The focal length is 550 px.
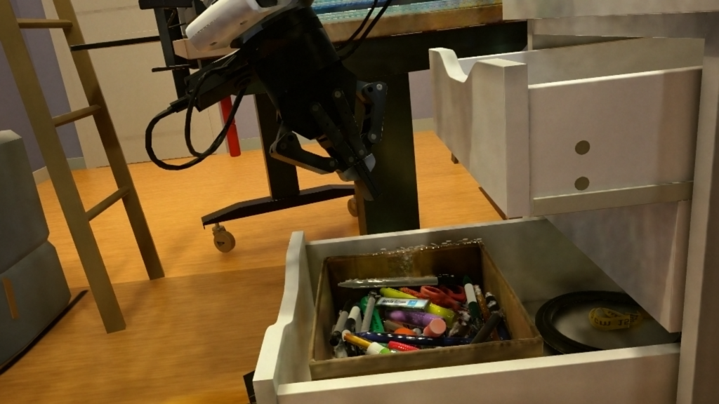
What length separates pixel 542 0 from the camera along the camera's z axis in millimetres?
564

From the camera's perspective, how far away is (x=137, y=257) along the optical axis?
6.626 ft

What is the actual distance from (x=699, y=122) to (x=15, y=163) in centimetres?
161.4

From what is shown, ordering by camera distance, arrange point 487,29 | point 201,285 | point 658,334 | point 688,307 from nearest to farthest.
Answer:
point 688,307, point 658,334, point 487,29, point 201,285

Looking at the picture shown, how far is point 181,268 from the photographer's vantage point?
1.877m

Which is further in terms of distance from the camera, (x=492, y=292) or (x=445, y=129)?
(x=492, y=292)

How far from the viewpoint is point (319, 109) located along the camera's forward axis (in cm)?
49.0

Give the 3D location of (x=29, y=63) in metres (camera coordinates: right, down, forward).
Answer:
(-0.841, -0.354, 1.404)

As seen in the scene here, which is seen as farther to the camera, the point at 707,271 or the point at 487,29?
the point at 487,29

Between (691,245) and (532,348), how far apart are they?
6.07 inches

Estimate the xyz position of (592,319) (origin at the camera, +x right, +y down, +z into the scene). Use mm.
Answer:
(282, 142, 664)

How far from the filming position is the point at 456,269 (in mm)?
690

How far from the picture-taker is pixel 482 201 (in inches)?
86.11

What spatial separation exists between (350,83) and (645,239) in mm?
281

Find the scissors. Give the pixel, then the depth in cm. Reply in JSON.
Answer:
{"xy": [446, 294], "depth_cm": 66.4}

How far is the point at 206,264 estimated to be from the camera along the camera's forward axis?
1888 mm

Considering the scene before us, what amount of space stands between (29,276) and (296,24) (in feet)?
4.473

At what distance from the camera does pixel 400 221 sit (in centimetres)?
98.7

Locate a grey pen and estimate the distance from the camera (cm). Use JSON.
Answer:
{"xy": [397, 282], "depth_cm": 68.0}
